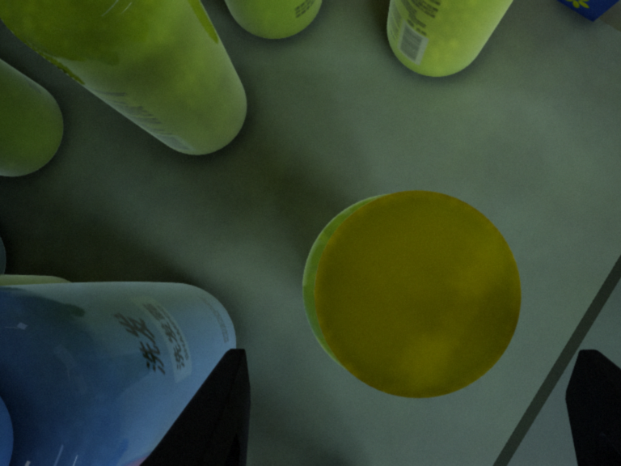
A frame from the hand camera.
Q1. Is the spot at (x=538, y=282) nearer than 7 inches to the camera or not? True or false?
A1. False.

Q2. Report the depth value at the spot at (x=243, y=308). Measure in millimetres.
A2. ~314 millimetres.

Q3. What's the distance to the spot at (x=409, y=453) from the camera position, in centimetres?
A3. ~30.5 centimetres.

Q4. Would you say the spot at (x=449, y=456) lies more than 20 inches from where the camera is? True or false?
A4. False.

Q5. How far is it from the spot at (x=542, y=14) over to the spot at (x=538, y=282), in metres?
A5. ~0.134 metres.

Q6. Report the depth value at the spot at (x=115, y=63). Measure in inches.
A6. ~7.2 inches.

